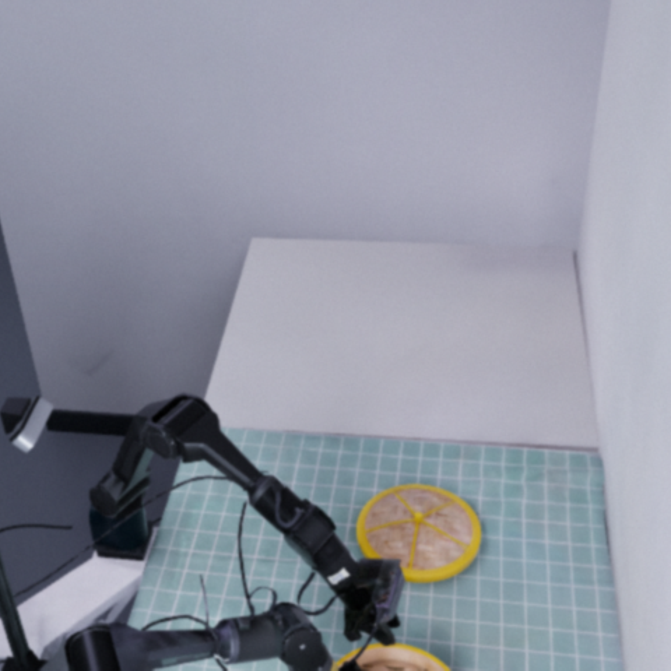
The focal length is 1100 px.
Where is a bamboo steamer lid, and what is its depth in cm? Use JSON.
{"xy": [422, 516], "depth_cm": 194.2}
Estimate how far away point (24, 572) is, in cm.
291.6
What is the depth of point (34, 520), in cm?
306.5
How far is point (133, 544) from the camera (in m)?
1.938
